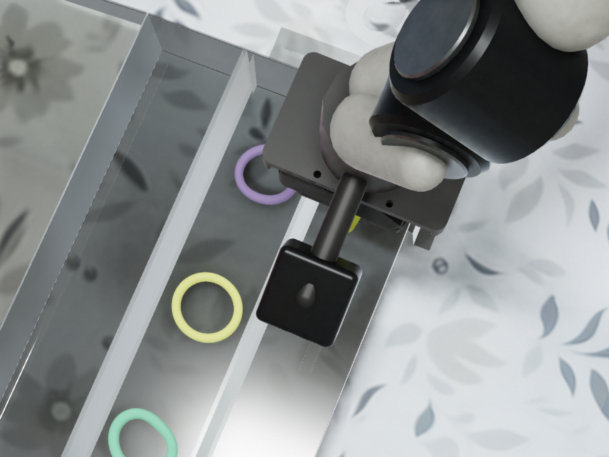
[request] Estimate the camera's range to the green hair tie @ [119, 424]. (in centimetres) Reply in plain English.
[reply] Depth: 84.8 cm.
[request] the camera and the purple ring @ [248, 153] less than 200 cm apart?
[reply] yep
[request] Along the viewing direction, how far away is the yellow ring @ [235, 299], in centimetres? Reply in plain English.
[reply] Roughly 86.4 cm.
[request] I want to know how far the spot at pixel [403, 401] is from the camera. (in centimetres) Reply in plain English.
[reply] 85.7 cm from the camera.
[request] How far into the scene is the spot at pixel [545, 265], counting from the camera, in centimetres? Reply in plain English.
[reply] That's 87.4 cm.
